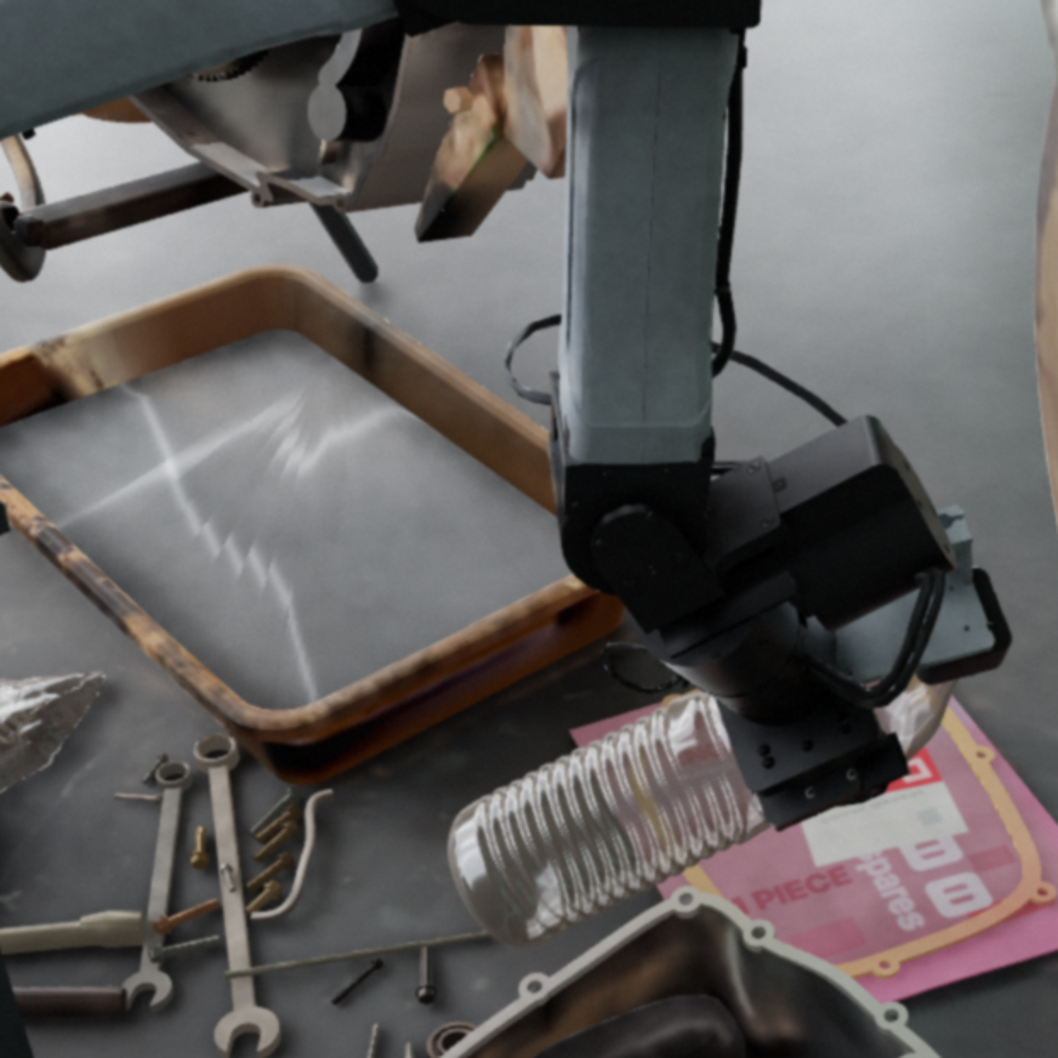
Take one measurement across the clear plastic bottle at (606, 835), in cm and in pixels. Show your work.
Real size ≈ 7.6 cm
Endpoints: (566, 755), (636, 895)
Size in the image = √((636 - 566)² + (895 - 755)²) = 157 px
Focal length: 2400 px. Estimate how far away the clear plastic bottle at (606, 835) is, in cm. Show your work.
Depth = focal length × real size / size in the image = 2400 × 7.6 / 157 = 116.2 cm
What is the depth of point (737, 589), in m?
0.962
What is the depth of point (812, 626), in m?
1.025
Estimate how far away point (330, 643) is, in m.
1.381
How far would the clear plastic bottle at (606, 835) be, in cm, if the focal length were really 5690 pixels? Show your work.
Depth = focal length × real size / size in the image = 5690 × 7.6 / 157 = 275.4 cm
